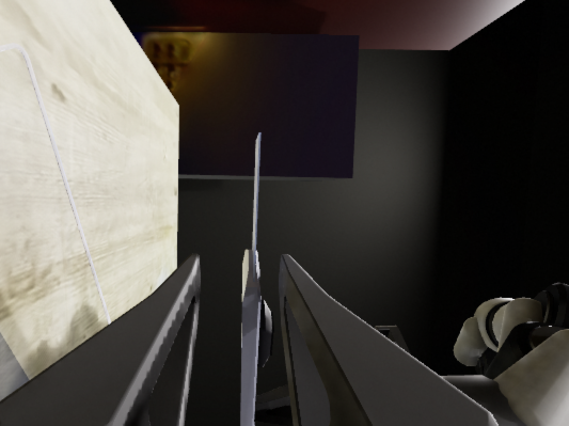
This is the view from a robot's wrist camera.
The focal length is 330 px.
What is the fingertip distance to the spot at (547, 387)?

0.188 metres.

Quick one: is the spot at (518, 394) leftward of the tool tip? (Y/N)

N.

Figure out the distance from the fingertips to the spot at (485, 334).

0.432 metres.

